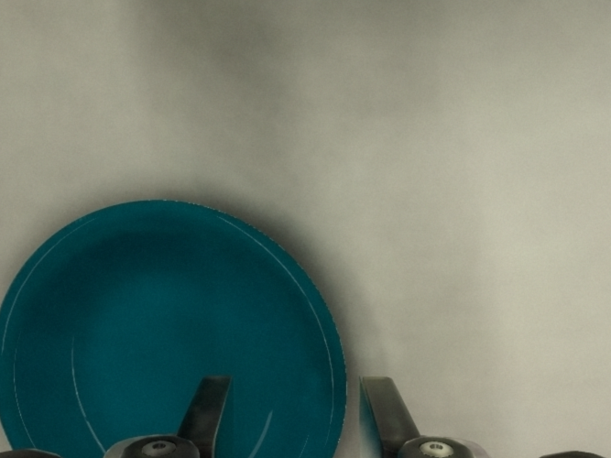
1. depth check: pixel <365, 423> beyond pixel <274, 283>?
nope
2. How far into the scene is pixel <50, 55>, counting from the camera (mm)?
184 mm
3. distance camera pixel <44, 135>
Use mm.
187 mm
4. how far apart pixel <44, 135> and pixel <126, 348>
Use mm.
66 mm
